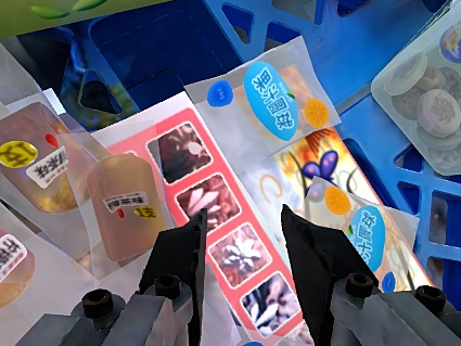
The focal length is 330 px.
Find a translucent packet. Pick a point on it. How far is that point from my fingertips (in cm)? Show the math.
Where the fingertips would meet: pixel (243, 212), depth ≈ 13.4 cm
Translucent packet: pixel (242, 97), depth ≈ 25.0 cm
Ahead = object depth - fingertip depth = 25.0 - 13.4 = 11.6 cm
Right of the fingertips ≈ 0.1 cm
Down from the fingertips ≈ -8.5 cm
Straight-line distance = sqrt(ahead^2 + right^2 + down^2) = sqrt(11.6^2 + 0.1^2 + (-8.5)^2) = 14.4 cm
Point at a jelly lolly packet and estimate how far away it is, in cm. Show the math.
Pixel: (120, 215)
Opposite edges: (105, 129), (138, 257)
Apparent size = sqrt((138 - 105)^2 + (257 - 129)^2) = 132 px
Physical size ≈ 7.1 cm
Depth = focal length * physical size / apparent size = 330 * 7.1 / 132 = 17.8 cm
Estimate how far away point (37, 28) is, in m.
0.241
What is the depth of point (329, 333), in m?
0.081
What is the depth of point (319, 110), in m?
0.271
